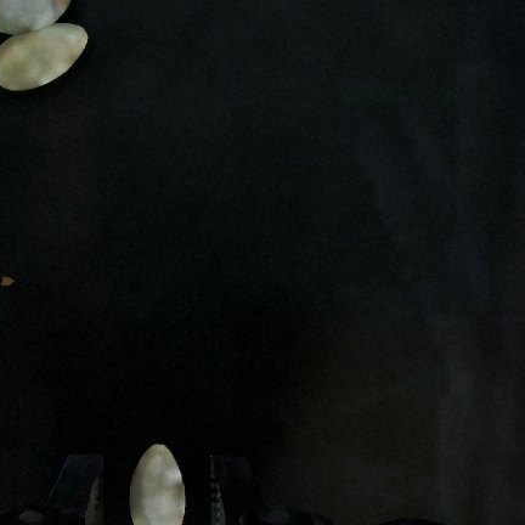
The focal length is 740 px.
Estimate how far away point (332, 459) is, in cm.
16.5
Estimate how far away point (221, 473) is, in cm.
14.5
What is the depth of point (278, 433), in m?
0.165
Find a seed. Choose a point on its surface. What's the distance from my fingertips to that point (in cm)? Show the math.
Where the fingertips would meet: pixel (156, 502), depth ≈ 15.9 cm
Seed: pixel (153, 475), depth ≈ 16.2 cm
Forward = object depth − fingertip depth = 16.2 − 15.9 = 0.3 cm
Right of the fingertips ≈ -0.1 cm
Down from the fingertips ≈ -0.5 cm
Distance = √(forward² + right² + down²) = √(0.3² + (-0.1)² + (-0.5)²) = 0.6 cm
